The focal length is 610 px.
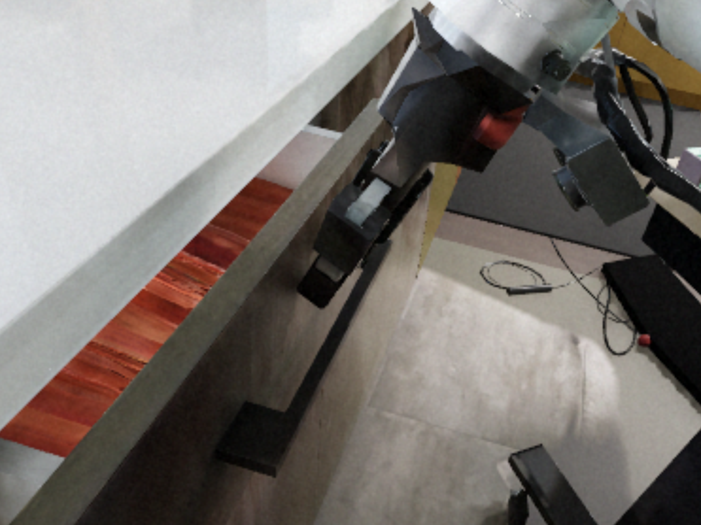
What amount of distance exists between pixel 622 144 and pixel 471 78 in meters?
0.076

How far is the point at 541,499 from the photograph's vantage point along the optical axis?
1.020 metres

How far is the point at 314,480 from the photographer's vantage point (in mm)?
866

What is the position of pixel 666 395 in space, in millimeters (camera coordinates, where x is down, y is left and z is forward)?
(316, -749, 1363)

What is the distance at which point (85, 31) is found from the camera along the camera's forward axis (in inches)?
18.26

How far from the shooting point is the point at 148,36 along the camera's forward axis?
1.533 ft

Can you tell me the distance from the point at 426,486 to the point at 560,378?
1.482 ft

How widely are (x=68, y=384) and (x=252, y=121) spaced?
18.1 cm

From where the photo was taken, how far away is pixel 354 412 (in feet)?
3.499

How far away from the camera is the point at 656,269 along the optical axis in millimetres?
1718

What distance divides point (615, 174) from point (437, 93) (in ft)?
0.299

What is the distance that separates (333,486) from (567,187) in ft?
3.242

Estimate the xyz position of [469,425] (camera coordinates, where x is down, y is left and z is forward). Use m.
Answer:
(0.347, -0.255, 1.267)

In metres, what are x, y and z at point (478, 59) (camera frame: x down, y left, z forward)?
(-0.094, -0.060, 0.281)

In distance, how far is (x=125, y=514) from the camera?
24.7 cm

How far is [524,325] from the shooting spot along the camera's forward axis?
1.530 meters

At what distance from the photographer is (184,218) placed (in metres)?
0.325

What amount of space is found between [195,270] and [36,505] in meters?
0.245
